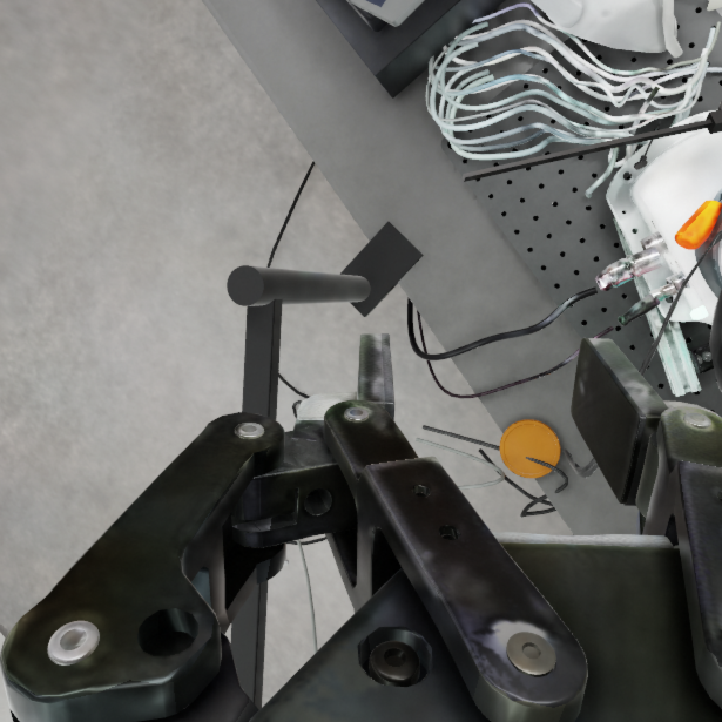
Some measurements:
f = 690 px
1. Where along the depth axis is the round orange lid at pixel column 527, row 439, counting from the camera? I need it in meters.
0.811
2. Of the spot at column 700, row 386 and the spot at column 667, row 471, which is a longer way from the camera?
spot at column 700, row 386
3. Please estimate how far the round orange lid at pixel column 527, row 439 lies from the spot at column 362, row 344. I need it in meters.
0.687
4. Which is at a greater distance from the camera, the spot at column 204, row 191 or the spot at column 362, row 344?
spot at column 204, row 191
5. Tell me the distance between the camera and the spot at column 157, row 686. I need it in meters.
0.073
6. Give me the depth of the spot at column 700, row 413. I need it in meters.
0.127
7. What is the distance between the camera and the spot at column 581, row 321? I need it in meters.
0.775
